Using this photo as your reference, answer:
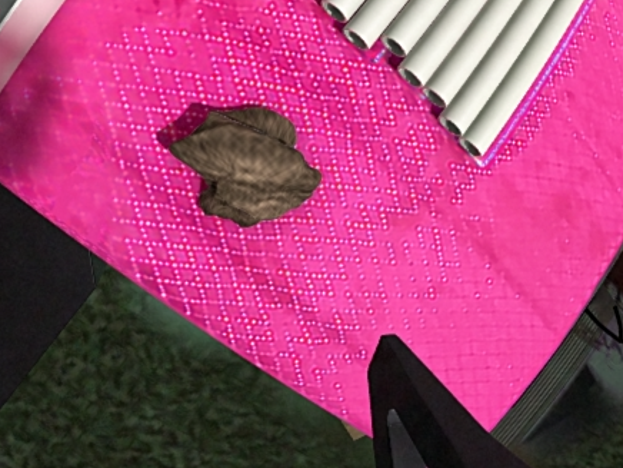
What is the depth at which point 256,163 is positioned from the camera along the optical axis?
25.0cm

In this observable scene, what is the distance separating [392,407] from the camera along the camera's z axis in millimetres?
96

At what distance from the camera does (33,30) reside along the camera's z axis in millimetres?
220

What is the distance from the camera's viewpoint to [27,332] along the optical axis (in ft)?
2.496

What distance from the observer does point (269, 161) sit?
9.87 inches

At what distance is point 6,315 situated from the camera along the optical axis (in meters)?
0.746

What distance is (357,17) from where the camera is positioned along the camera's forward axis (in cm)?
26.0

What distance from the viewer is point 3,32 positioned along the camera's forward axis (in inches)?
7.36

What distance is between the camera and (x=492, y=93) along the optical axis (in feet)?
0.966
